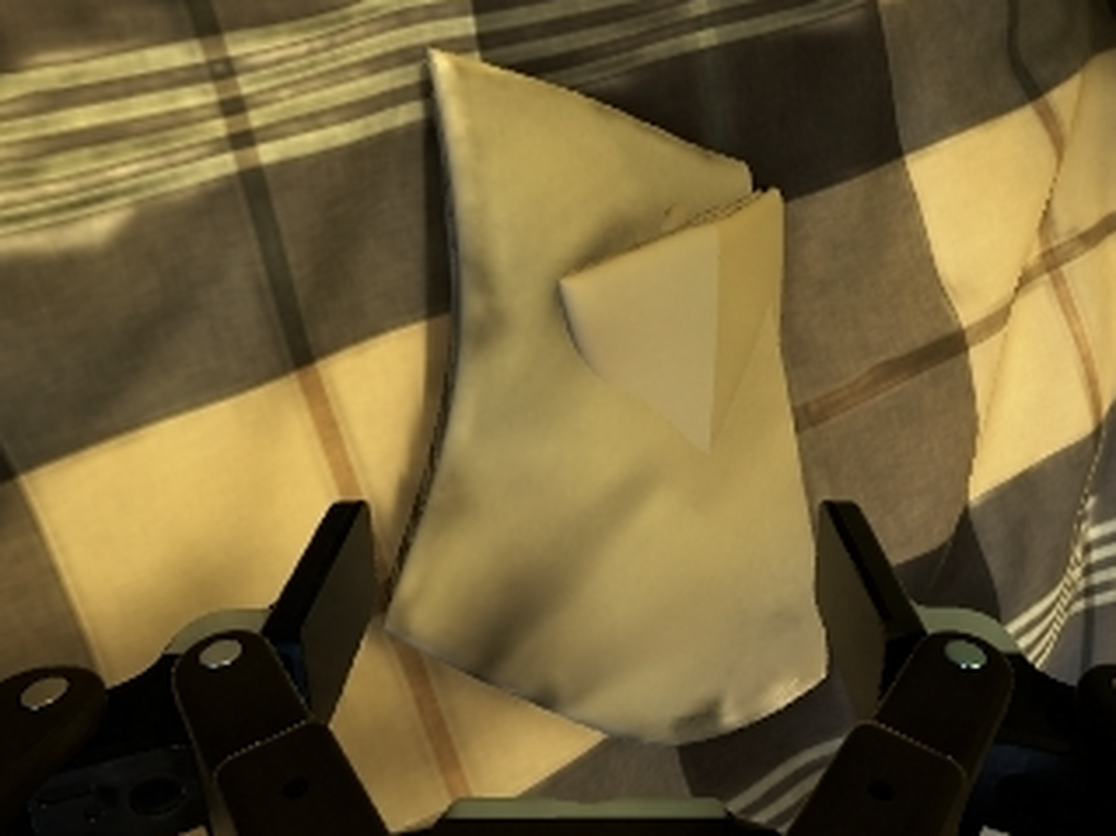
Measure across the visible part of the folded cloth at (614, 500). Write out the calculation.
Actual size: about 19.8 cm
Edges: (598, 730), (642, 122)
Size in pixels = sqrt((642 - 598)^2 + (730 - 122)^2) = 610 px
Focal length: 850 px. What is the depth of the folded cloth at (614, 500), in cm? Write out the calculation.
Depth = focal length * actual size / size in pixels = 850 * 19.8 / 610 = 27.6 cm
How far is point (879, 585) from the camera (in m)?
0.12
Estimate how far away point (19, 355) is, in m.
0.21
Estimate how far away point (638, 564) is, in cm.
27.0
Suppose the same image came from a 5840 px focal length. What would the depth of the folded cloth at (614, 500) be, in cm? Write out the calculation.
Depth = focal length * actual size / size in pixels = 5840 * 19.8 / 610 = 189.6 cm
